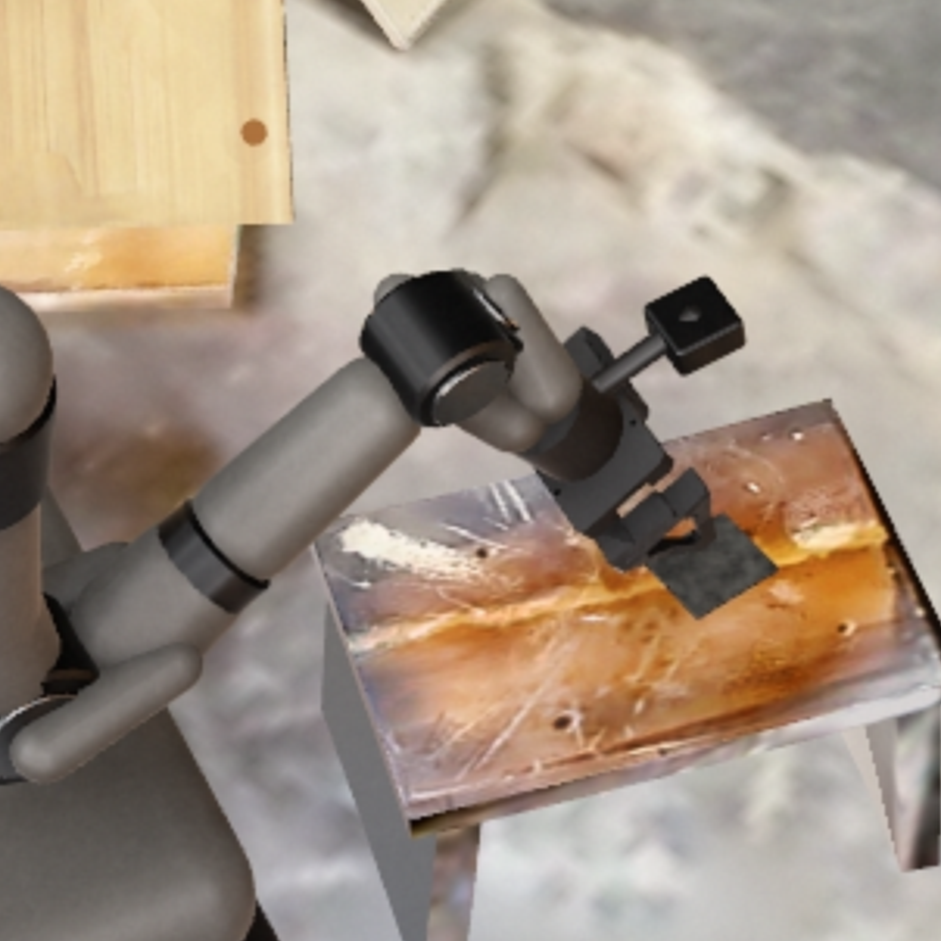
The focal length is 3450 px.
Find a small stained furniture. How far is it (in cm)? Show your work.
Location: (468, 621)
Edges: (343, 763), (937, 618)
Apparent size = √((937 - 343)² + (763 - 618)²) = 611 px
Physical size ≈ 38.4 cm
Distance = focal length × physical size / apparent size = 3450 × 38.4 / 611 = 216.8 cm
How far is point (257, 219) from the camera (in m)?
2.463
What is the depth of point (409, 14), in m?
2.517
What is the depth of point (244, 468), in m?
1.769
